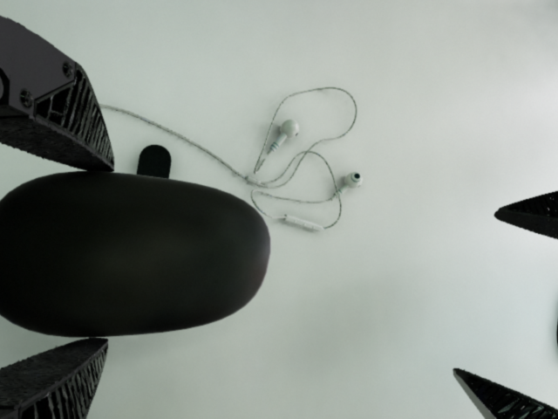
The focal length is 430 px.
Q: what is distance of the black mouse at (39, 261) to the camera
(Unit: mm) Just the number.
A: 160
Q: what is distance of the earbud at (350, 181) to the camera
(Unit: mm) Just the number.
A: 365
Q: what is distance of point (180, 204) to the camera
(Unit: mm) Just the number.
A: 179
